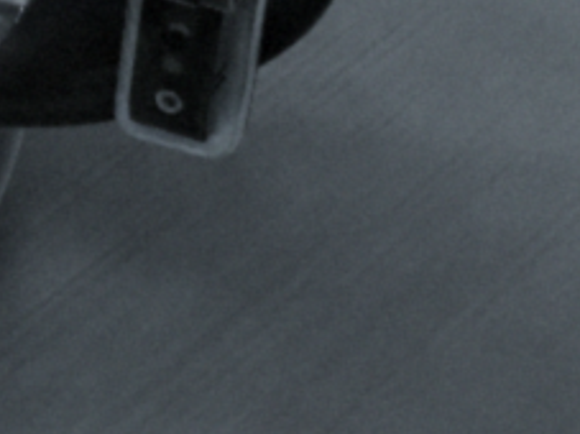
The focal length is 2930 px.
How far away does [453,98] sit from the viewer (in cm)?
70.0

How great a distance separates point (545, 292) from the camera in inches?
25.17

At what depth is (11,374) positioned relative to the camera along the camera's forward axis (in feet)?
1.991

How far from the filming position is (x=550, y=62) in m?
0.715

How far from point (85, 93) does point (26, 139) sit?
16.6cm

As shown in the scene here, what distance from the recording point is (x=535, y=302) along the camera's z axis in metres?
0.636

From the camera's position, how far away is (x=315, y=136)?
683 millimetres

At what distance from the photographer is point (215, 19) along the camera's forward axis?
477 millimetres

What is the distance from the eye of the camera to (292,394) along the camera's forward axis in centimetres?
60.6

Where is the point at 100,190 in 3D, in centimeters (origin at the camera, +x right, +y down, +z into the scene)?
(-4.3, -0.6, 66.2)

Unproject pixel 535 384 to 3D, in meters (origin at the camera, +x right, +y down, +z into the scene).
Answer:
(0.051, 0.035, 0.613)

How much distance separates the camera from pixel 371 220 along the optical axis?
65.7 cm

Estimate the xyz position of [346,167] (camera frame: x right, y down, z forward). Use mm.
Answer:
(13, -11, 674)
